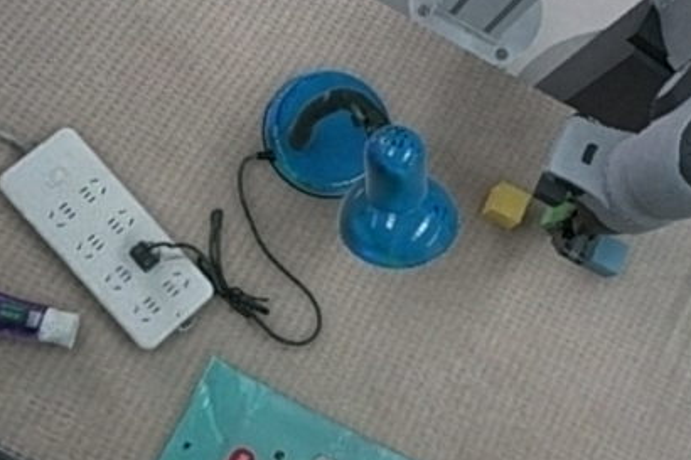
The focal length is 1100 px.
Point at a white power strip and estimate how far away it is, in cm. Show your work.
Position in the image: (96, 223)
Opposite edges: (69, 267), (139, 205)
Size in pixels = √((139 − 69)² + (267 − 205)²) = 94 px
Physical size ≈ 9.0 cm
Distance = focal length × physical size / size in pixels = 1100 × 9.0 / 94 = 105.3 cm
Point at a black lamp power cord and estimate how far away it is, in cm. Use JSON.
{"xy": [248, 304], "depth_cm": 112.5}
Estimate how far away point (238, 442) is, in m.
1.075
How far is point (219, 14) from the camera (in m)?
1.208
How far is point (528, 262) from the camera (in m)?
1.227
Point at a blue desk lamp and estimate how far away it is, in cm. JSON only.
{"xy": [381, 172], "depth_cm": 95.4}
